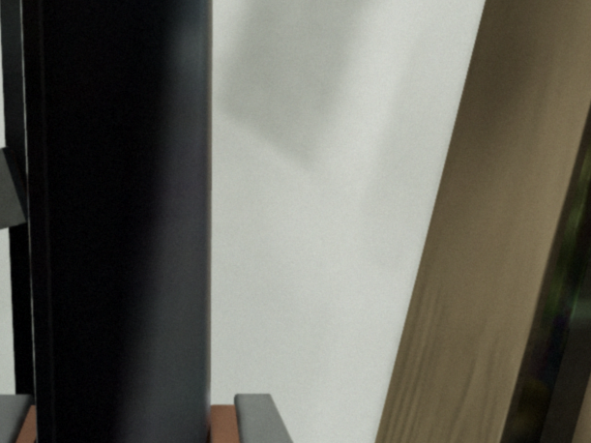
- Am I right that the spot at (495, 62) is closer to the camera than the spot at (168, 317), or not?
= No.
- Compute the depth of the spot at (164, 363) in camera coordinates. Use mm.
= 117
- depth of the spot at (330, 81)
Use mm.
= 733
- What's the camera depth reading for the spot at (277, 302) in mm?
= 746
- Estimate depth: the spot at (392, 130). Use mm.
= 707
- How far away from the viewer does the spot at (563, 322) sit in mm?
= 636
